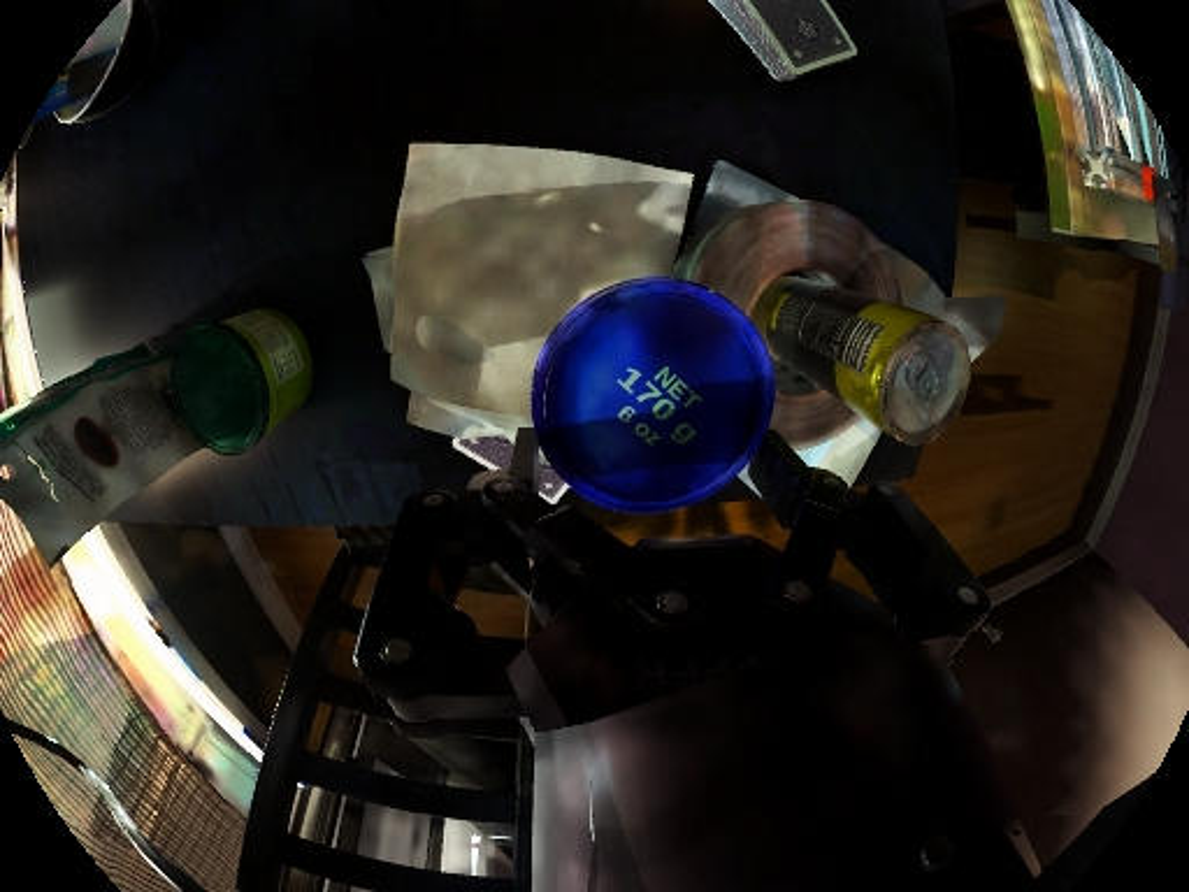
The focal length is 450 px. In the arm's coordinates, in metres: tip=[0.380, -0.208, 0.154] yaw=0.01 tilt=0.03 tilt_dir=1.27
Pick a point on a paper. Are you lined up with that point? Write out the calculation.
Paper: at (602, 226)
Spot straight below the gripper: (615, 363)
Offset right in the picture ≈ -0.011 m
Offset up in the picture ≈ 0.082 m
Picture right, in the arm's axes = (cos(yaw), sin(yaw)) = (cos(0.01), sin(0.01)) = (1.000, 0.010)
Picture up, in the arm's axes = (-sin(yaw), cos(yaw)) = (-0.010, 1.000)
Move = offset right × picture right + offset up × picture up = -0.011 × (1.000, 0.010) + 0.082 × (-0.010, 1.000) = (-0.012, 0.082) m
New position = tip + move = (0.380, -0.208) + (-0.012, 0.082) = (0.368, -0.126) m
Length of the move = √((-0.012)² + 0.082²) = 0.083 m
Lined up (within 0.02 m)? 0.083 ≥ 0.02, so no
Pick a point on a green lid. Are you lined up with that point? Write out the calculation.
Green lid: at (226, 403)
Spot straight below the gripper: (615, 363)
Offset right in the picture ≈ -0.243 m
Offset up in the picture ≈ -0.002 m
Picture right, in the arm's axes = (cos(yaw), sin(yaw)) = (cos(0.01), sin(0.01)) = (1.000, 0.010)
Picture up, in the arm's axes = (-sin(yaw), cos(yaw)) = (-0.010, 1.000)
Move = offset right × picture right + offset up × picture up = -0.243 × (1.000, 0.010) + (-0.002) × (-0.010, 1.000) = (-0.243, -0.004) m
New position = tip + move = (0.380, -0.208) + (-0.243, -0.004) = (0.137, -0.212) m
Length of the move = √((-0.243)² + (-0.004)²) = 0.243 m
Lined up (within 0.02 m)? 0.243 ≥ 0.02, so no
